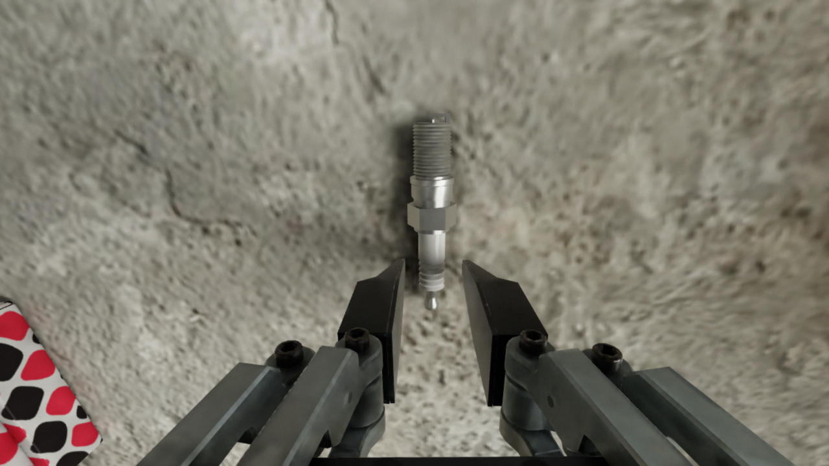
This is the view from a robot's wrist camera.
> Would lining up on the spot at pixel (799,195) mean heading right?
yes
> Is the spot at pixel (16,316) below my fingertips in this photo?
yes
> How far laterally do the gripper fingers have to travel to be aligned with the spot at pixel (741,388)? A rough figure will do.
right 15 cm
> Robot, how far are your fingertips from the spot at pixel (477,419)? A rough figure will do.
9 cm
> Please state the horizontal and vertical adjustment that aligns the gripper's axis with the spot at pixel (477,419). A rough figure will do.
right 2 cm, then down 9 cm
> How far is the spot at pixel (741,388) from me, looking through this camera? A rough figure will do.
16 cm
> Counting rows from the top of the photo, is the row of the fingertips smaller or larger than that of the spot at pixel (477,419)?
smaller
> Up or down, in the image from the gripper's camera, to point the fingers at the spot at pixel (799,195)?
up
